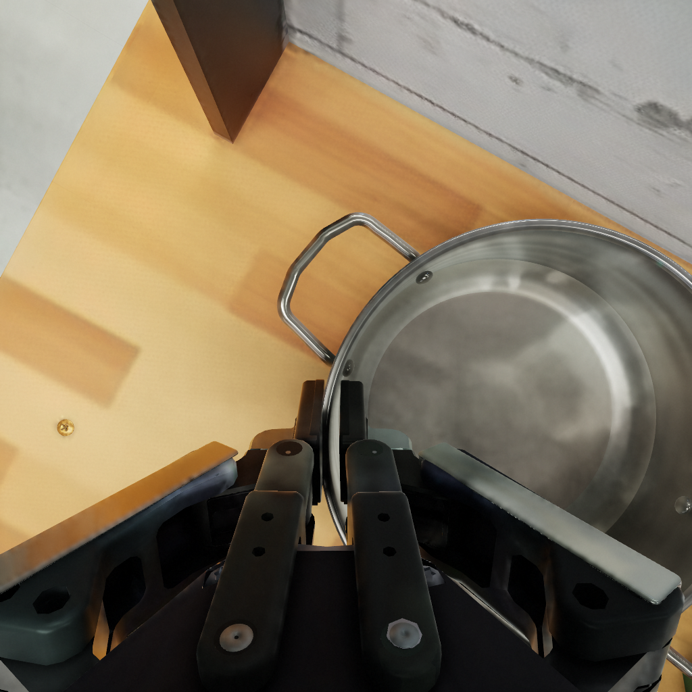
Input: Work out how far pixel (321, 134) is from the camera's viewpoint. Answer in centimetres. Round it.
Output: 24
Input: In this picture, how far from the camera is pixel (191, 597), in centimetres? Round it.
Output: 10
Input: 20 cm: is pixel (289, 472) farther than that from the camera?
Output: no
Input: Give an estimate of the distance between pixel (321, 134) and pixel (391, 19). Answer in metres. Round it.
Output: 0.06
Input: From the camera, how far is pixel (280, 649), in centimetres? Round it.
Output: 9
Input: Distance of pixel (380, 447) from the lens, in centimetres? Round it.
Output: 14
